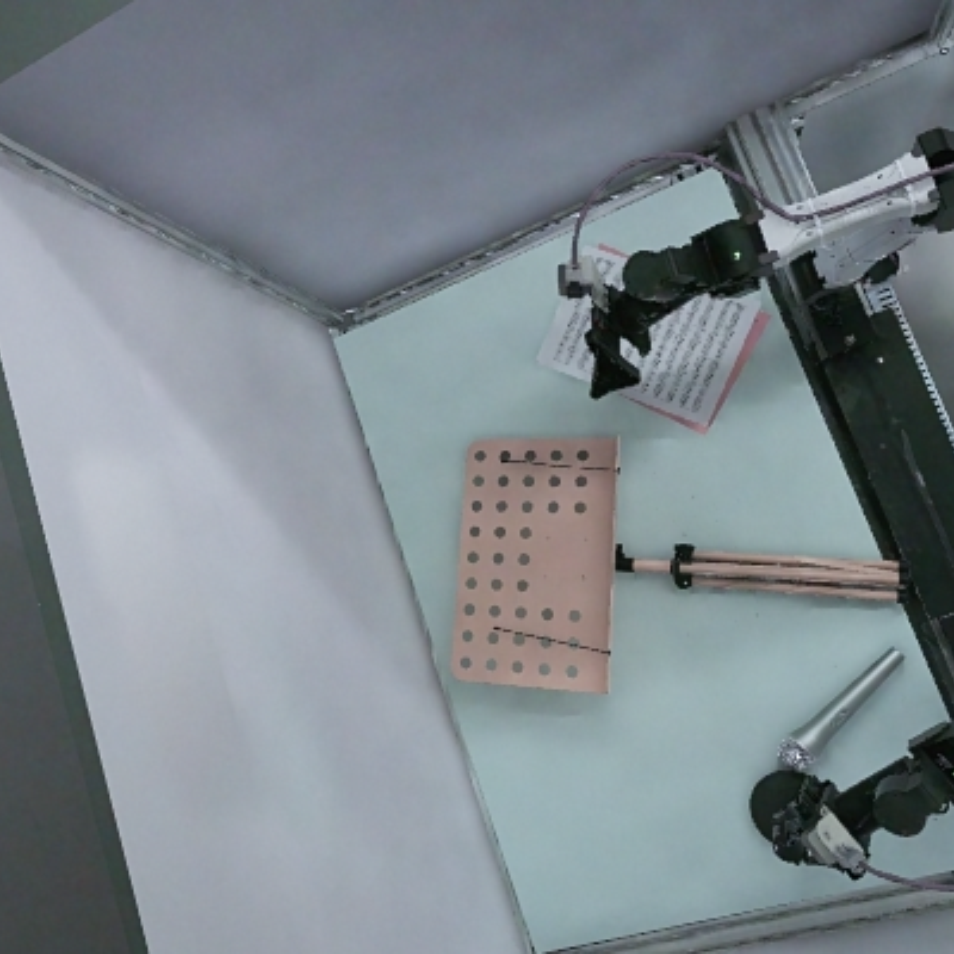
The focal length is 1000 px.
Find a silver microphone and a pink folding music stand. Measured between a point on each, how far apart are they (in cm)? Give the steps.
Silver microphone: at (812, 735), depth ~ 145.8 cm
Pink folding music stand: at (590, 547), depth ~ 157.8 cm
Offset across the image ~ 39.9 cm
Depth offset = 157.8 - 145.8 = 12.0 cm
Distance = sqrt(offset across the image**2 + depth offset**2) = sqrt(39.9**2 + 12.0**2) = 41.7 cm
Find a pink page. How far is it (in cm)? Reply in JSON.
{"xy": [747, 344], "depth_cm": 156.3}
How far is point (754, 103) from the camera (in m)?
1.551
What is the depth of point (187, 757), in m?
0.985
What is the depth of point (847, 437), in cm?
150.9
